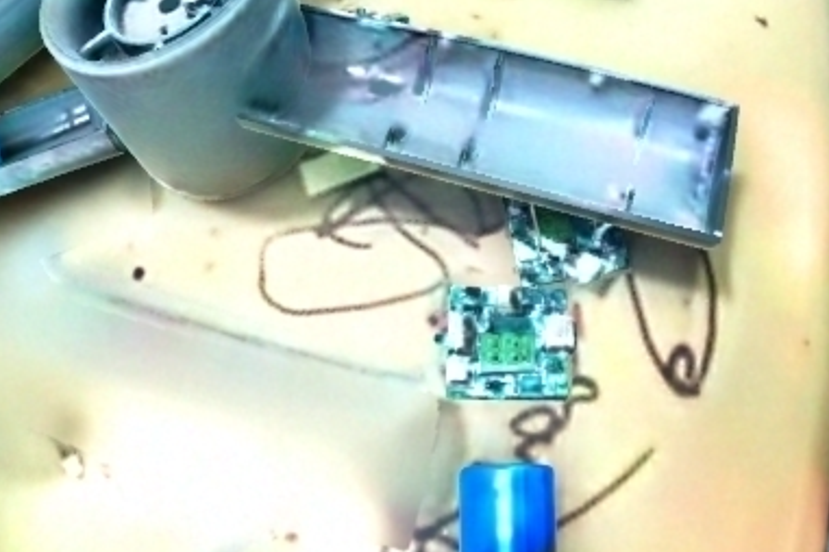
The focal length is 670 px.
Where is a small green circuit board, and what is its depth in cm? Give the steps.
Position in the image: (531, 331)
Edges: (435, 341), (576, 344)
Size in the image = √((576 − 435)² + (344 − 341)²) = 141 px
Actual size ≈ 2.9 cm
Distance = focal length × actual size ÷ size in the image = 670 × 2.9 ÷ 141 = 13.8 cm
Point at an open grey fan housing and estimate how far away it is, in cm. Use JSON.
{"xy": [122, 14], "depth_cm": 13.2}
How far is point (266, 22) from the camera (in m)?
0.13
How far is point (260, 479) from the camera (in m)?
0.13
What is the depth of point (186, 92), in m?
0.12
